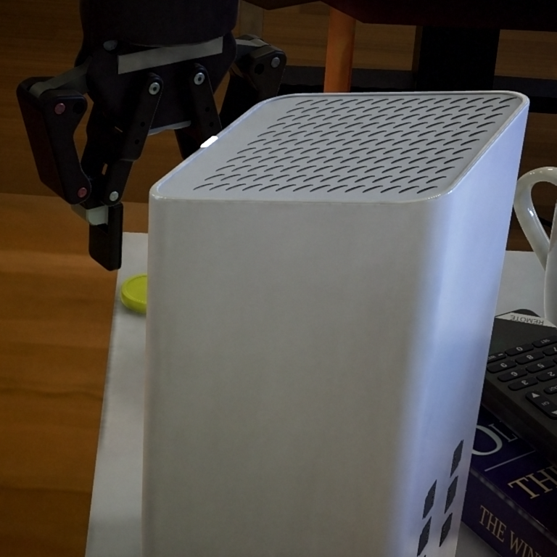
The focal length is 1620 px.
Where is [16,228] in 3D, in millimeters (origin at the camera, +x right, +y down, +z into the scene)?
(-358, -69, 2211)

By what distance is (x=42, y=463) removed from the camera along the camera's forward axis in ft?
5.73

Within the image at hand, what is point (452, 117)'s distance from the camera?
0.55 metres

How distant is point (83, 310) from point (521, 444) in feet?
4.53

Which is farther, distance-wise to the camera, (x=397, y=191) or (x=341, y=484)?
(x=341, y=484)

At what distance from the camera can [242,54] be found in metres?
0.80

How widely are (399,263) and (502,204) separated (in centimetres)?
7.7

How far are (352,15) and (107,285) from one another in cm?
97.9

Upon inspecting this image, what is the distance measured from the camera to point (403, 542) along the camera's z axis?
552mm

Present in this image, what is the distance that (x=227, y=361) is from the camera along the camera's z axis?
534 millimetres

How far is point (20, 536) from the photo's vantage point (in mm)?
1638

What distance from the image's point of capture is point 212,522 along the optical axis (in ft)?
1.86

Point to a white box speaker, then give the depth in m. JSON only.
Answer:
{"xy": [352, 399], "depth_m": 0.519}

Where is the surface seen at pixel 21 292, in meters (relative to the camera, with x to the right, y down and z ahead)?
(-0.327, 0.018, 2.061)

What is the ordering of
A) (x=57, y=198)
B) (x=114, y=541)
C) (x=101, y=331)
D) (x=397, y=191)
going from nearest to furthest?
(x=397, y=191), (x=114, y=541), (x=101, y=331), (x=57, y=198)

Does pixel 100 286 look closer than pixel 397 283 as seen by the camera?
No

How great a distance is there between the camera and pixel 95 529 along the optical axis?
2.207 ft

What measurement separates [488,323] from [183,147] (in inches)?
11.16
